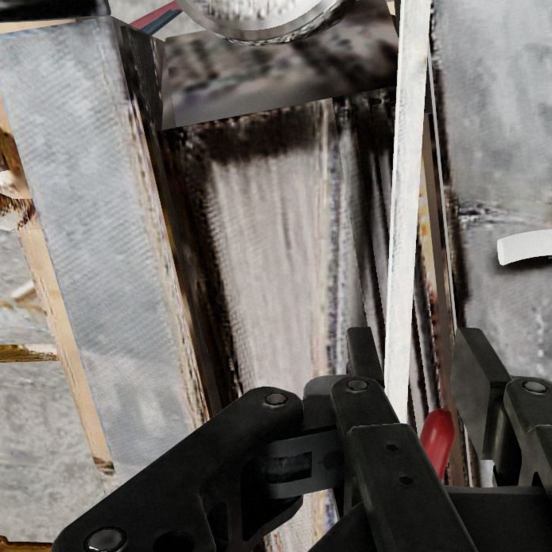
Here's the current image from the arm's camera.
the cream stick seen at (x=410, y=81) camera range	16.3 cm
pixel (x=492, y=407) camera range	13.1 cm
pixel (x=424, y=316) camera range	20.2 cm
pixel (x=325, y=278) camera range	18.4 cm
pixel (x=285, y=429) camera range	11.4 cm
pixel (x=316, y=149) camera range	17.3 cm
pixel (x=534, y=68) depth estimate	17.2 cm
